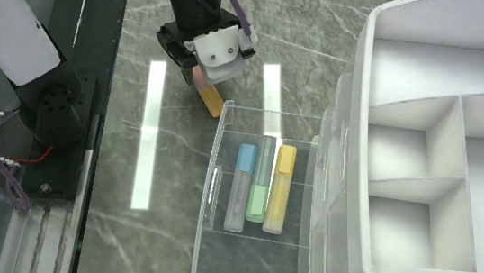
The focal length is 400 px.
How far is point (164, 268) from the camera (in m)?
0.49
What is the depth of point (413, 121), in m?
0.31
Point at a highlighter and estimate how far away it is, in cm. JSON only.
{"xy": [259, 170], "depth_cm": 50.3}
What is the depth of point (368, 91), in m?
0.31
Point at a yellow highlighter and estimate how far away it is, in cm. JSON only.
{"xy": [275, 199], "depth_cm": 48.7}
